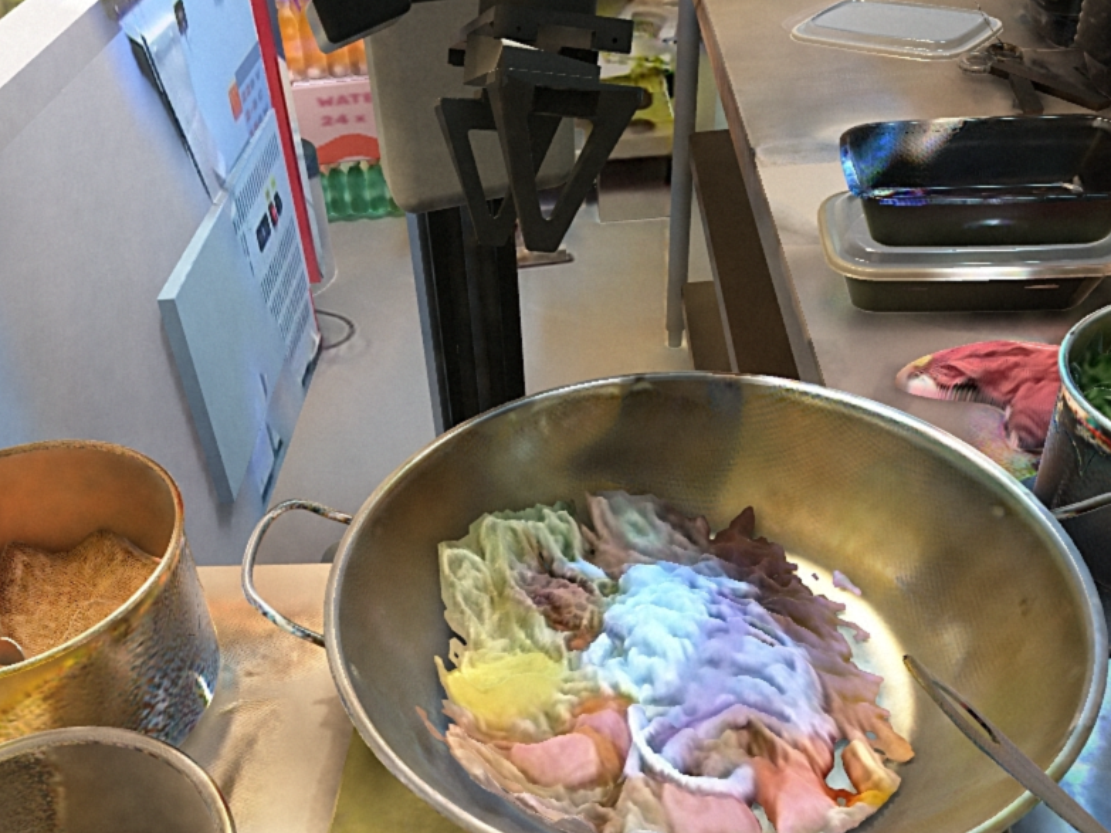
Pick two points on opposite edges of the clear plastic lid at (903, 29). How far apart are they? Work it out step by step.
Actual span: about 19.6 cm
Edge pixels: (810, 18), (990, 40)
Apparent span = sqrt((990 - 810)^2 + (40 - 18)^2) = 181 px
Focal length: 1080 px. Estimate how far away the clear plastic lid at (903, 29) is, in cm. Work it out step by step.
Distance from the camera = focal length * actual span / apparent span = 1080 * 19.6 / 181 = 117.0 cm
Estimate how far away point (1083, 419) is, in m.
0.545
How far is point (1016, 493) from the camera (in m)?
0.520
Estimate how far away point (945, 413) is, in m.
0.703
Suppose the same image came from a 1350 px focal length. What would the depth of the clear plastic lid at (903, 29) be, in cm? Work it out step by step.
Distance from the camera = focal length * actual span / apparent span = 1350 * 19.6 / 181 = 146.2 cm
